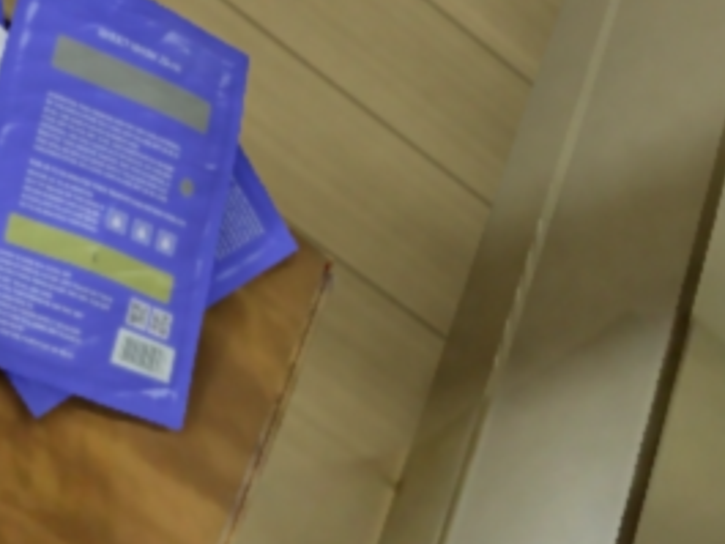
The purple packet at pixel (143, 86) is at a depth of 0.88 metres.
Between the purple packet at pixel (143, 86) and the spot at (264, 69), the distance is 1.15 metres.
Between the spot at (485, 168) and the spot at (77, 1), the one closer to the camera is the spot at (77, 1).
The spot at (264, 69) sits 2.02 metres from the camera.
Seen from the camera, of the spot at (135, 313) and the spot at (365, 302) the further one is the spot at (365, 302).
